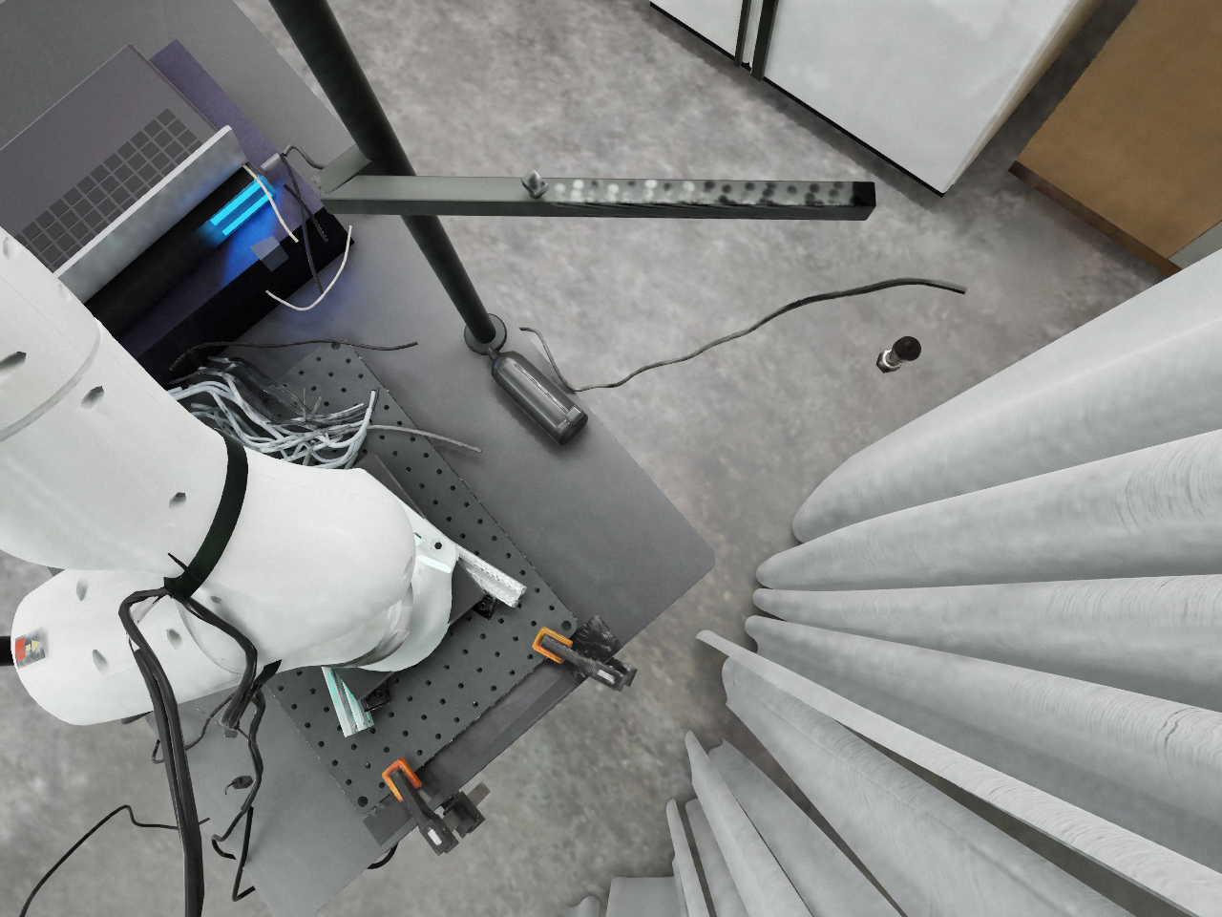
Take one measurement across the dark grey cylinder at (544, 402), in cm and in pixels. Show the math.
Actual span ≈ 14.5 cm
Edges: (488, 348), (577, 433)
Apparent span = √((577 - 488)² + (433 - 348)²) = 123 px
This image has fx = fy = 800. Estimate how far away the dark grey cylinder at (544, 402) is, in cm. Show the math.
Depth = focal length × actual span / apparent span = 800 × 14.5 / 123 = 94.3 cm
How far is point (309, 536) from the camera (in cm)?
47.1
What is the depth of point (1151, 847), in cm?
29.9
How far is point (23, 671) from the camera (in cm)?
47.9
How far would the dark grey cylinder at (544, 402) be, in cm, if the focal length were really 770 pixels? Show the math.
Depth = focal length × actual span / apparent span = 770 × 14.5 / 123 = 90.8 cm
